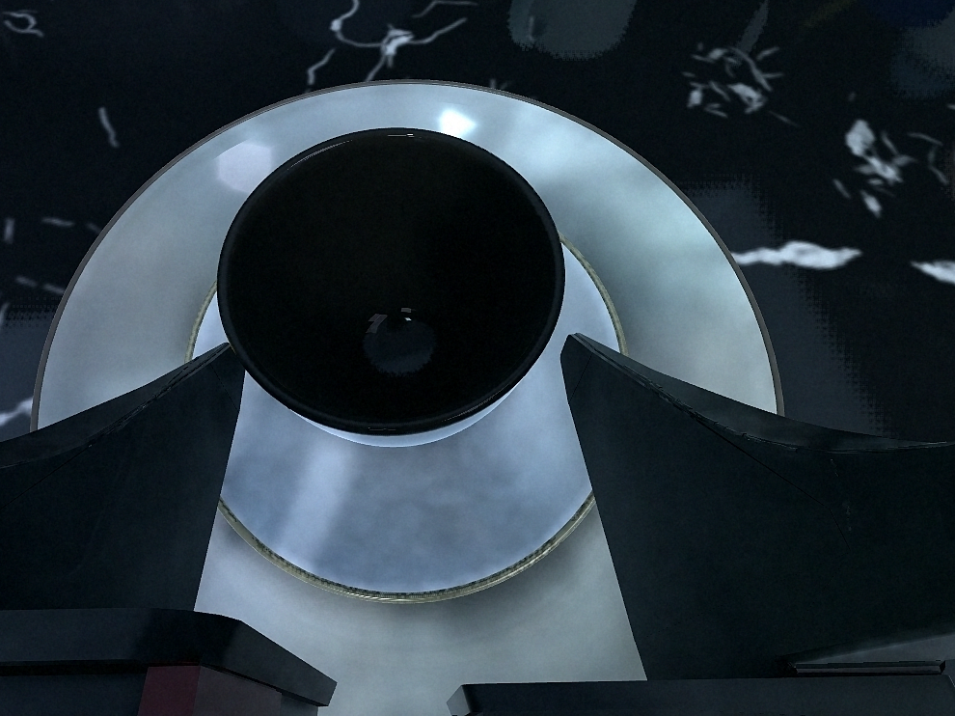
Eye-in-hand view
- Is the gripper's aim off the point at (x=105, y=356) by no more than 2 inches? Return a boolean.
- false
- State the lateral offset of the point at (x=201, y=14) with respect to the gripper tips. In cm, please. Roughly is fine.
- It comes to 12 centimeters left.
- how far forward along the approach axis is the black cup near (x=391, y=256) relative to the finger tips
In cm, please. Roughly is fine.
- Around 4 centimeters forward.
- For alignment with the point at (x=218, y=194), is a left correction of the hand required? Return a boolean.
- true
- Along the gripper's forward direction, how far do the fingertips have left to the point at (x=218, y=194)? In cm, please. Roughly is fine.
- Roughly 8 centimeters ahead of the tips.
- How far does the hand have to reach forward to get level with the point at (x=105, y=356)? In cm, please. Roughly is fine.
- About 2 centimeters, forward only.
